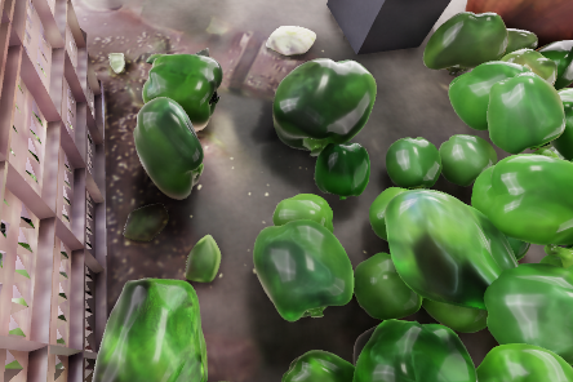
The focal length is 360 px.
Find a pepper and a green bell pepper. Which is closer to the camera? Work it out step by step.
Pepper: at (178, 149), depth ~ 36.2 cm
Green bell pepper: at (146, 356), depth ~ 26.9 cm
Comparison: 26.9 < 36.2
Closer to the camera: green bell pepper
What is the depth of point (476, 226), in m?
0.322
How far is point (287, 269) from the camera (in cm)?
31.8
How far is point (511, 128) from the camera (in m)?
0.395
